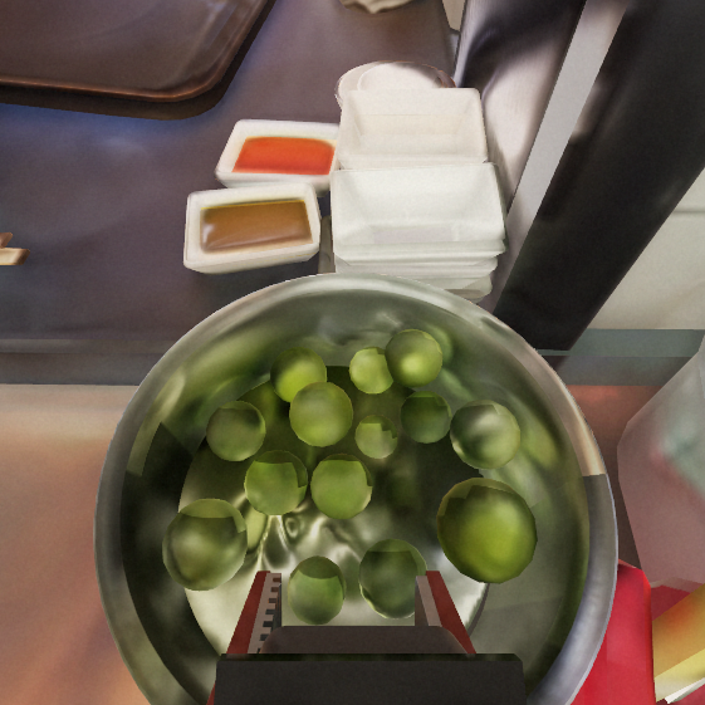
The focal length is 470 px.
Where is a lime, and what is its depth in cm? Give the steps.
Location: (481, 512)
Edges: (454, 567), (517, 493)
Span in the image = sqrt((517 - 454)**2 + (567 - 493)**2) = 97 px
True span ~ 3.2 cm
Depth = focal length * true span / span in the image = 470 * 3.2 / 97 = 15.5 cm
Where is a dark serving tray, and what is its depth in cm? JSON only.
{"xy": [174, 30], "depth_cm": 46.8}
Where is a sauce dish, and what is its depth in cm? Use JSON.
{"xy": [459, 233], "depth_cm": 23.8}
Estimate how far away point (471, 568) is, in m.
0.150
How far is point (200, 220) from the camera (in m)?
0.293
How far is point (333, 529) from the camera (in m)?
0.176
